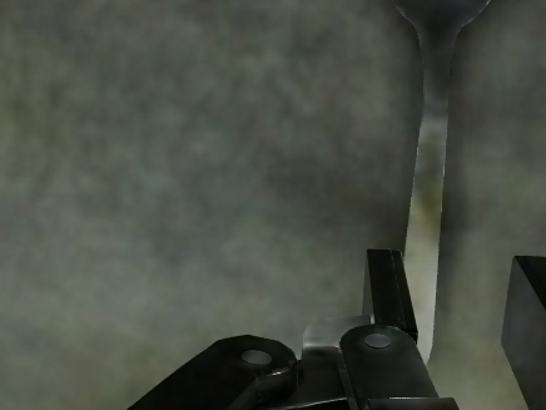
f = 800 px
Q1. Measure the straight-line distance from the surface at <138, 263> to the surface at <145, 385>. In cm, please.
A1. Around 3.1 cm.

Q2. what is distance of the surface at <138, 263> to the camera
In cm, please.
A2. Around 19.8 cm.

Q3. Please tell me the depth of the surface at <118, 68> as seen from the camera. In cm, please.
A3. Around 19.0 cm.

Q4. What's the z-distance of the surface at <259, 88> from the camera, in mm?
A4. Around 190 mm.

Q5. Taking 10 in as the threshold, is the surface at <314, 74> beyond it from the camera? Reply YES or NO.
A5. NO.

